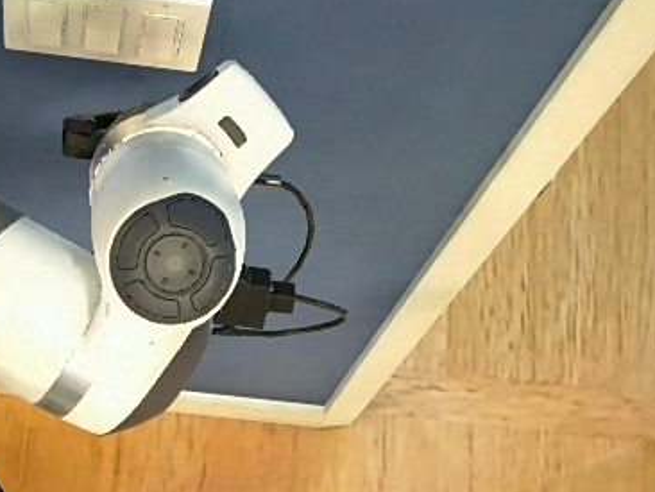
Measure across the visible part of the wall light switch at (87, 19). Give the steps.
Real size ≈ 16.0 cm
Endpoints: (3, 9), (203, 34)
Size in pixels = √((203 - 3)² + (34 - 9)²) = 202 px
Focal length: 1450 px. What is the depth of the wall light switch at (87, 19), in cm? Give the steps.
Distance from the camera = focal length × real size / size in pixels = 1450 × 16.0 / 202 = 114.9 cm
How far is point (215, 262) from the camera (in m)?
0.772
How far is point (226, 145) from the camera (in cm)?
89.5
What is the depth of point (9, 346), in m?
0.817
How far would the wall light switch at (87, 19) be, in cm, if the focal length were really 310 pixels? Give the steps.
Distance from the camera = focal length × real size / size in pixels = 310 × 16.0 / 202 = 24.6 cm
